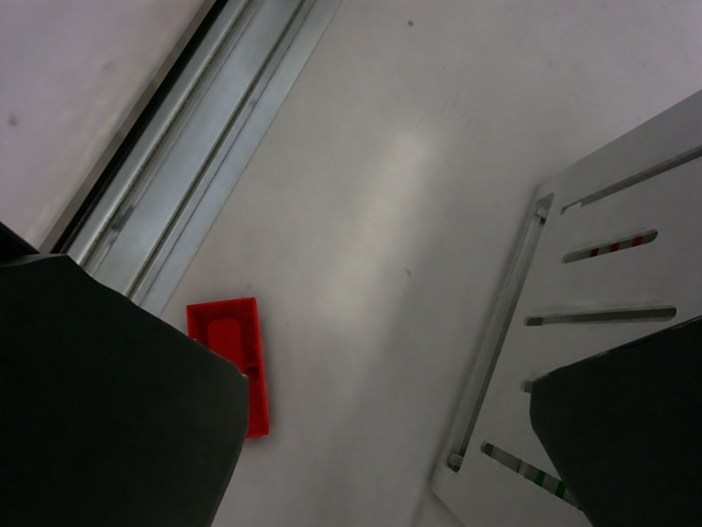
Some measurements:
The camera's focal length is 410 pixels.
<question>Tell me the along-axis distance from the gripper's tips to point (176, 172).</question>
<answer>approximately 17.0 cm</answer>
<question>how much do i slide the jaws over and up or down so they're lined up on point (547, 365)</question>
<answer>right: 7.4 cm and down: 4.3 cm</answer>
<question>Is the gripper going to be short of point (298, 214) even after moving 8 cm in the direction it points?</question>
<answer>yes</answer>
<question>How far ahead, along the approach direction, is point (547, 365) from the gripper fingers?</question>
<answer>approximately 7.1 cm</answer>
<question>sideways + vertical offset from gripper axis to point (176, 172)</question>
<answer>left: 11.1 cm and up: 2.7 cm</answer>
